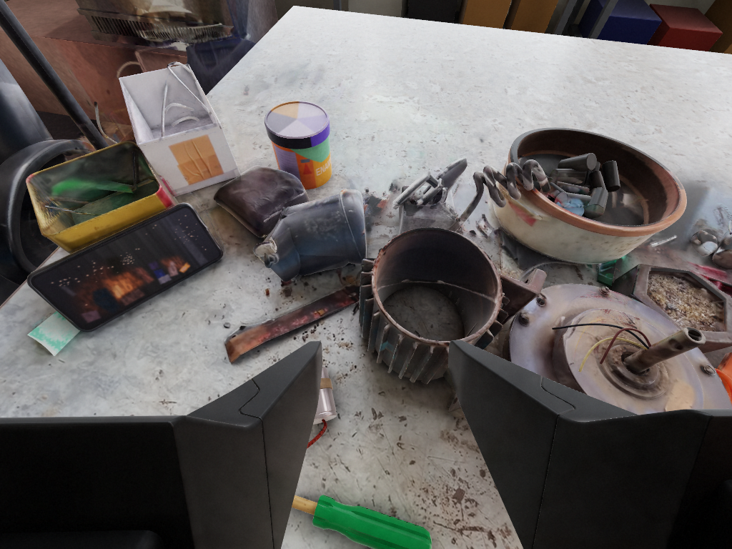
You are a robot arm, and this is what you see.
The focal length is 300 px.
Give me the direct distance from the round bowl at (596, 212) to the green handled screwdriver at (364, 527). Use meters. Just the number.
0.434
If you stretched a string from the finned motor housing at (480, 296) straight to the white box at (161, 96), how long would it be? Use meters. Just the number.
0.548
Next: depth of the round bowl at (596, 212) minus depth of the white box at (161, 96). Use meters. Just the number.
-0.081
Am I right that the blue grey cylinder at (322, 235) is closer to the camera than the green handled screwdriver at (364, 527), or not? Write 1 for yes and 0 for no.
0
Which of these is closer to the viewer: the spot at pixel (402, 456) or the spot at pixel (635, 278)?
spot at pixel (402, 456)
